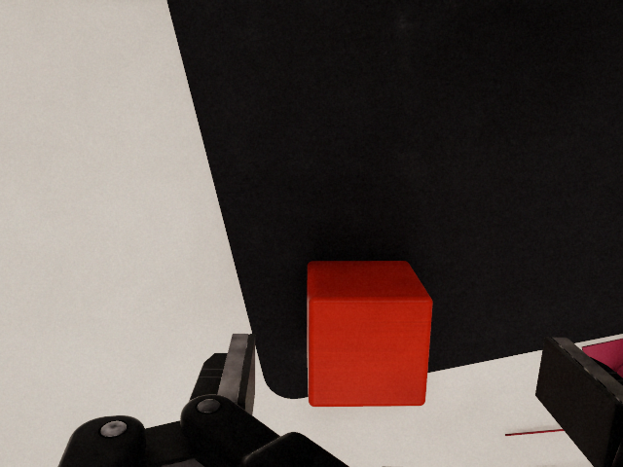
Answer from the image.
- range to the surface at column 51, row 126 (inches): 9.0
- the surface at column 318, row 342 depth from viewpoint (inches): 7.9
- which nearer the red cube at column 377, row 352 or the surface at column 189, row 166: red cube at column 377, row 352
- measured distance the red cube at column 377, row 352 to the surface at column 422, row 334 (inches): 0.8
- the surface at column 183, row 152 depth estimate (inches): 9.1
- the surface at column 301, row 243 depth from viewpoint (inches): 9.5
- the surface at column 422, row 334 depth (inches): 7.9
